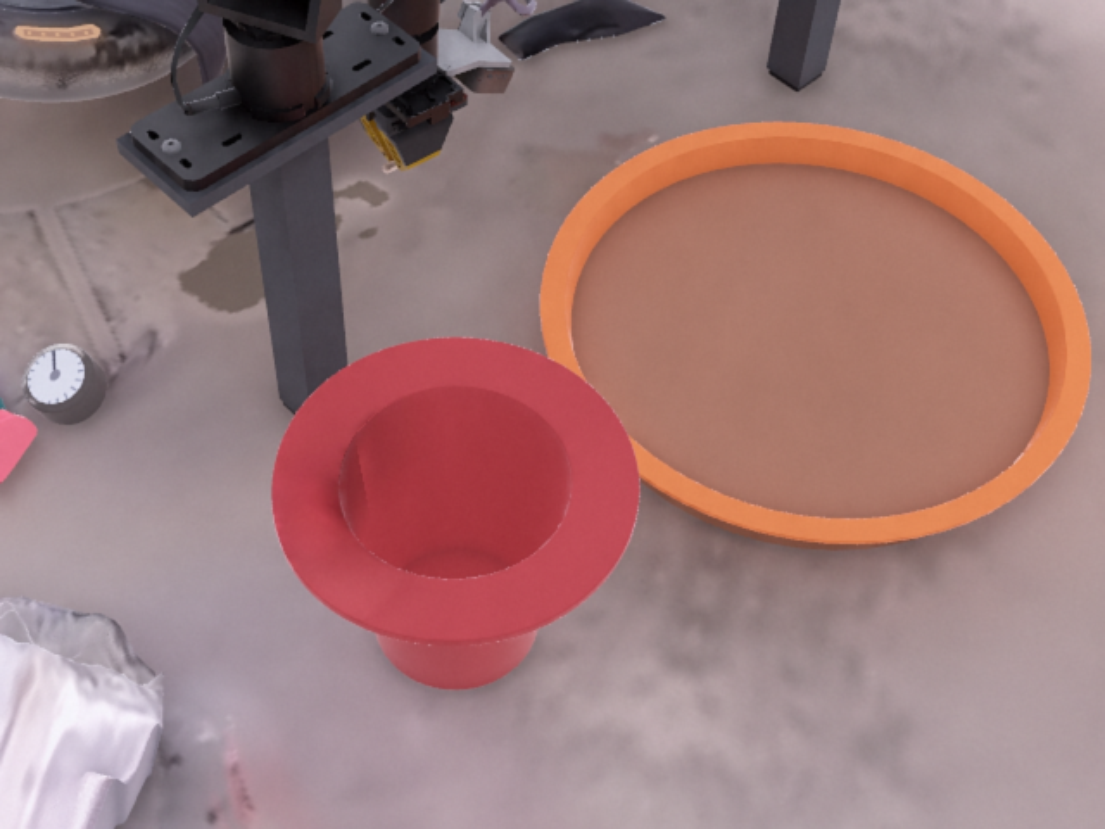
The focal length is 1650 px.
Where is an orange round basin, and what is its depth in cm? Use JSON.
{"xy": [731, 356], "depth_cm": 139.2}
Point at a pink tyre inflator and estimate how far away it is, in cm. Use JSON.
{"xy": [57, 373], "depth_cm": 133.9}
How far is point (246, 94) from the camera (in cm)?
107.2
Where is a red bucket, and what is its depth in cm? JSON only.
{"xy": [430, 551], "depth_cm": 128.7}
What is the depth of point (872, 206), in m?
1.508
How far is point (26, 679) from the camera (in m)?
1.088
